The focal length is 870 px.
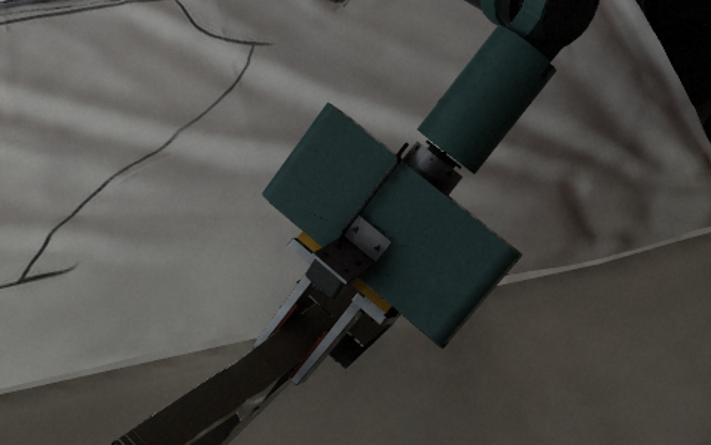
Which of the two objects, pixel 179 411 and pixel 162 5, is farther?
pixel 162 5

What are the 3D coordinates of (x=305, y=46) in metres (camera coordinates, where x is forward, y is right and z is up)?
(0.805, -0.046, 0.163)

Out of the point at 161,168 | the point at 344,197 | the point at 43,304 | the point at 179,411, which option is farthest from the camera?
the point at 161,168

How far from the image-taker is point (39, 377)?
642 millimetres

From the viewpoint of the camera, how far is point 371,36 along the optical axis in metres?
0.81

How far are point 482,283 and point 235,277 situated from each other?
9.47 inches

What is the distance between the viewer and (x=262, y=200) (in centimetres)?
72.4

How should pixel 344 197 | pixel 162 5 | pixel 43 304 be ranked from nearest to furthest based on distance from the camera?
pixel 344 197, pixel 43 304, pixel 162 5

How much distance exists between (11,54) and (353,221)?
0.43m

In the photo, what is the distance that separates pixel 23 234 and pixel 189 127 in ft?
0.54

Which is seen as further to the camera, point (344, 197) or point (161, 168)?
point (161, 168)

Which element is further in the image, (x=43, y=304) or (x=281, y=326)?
(x=43, y=304)

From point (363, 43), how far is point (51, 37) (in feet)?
0.95

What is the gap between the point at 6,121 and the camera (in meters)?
0.75

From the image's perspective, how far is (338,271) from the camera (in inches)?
19.96

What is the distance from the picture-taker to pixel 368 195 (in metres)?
0.54

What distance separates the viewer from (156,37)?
2.660ft

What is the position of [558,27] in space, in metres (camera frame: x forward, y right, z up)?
(0.530, 0.124, 0.119)

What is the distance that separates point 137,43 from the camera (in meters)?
0.80

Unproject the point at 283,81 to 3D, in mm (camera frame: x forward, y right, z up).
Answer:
(784, -65, 128)

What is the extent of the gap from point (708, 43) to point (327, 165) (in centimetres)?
123.4

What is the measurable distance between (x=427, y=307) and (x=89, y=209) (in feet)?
1.08

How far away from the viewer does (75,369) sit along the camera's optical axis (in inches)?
25.39
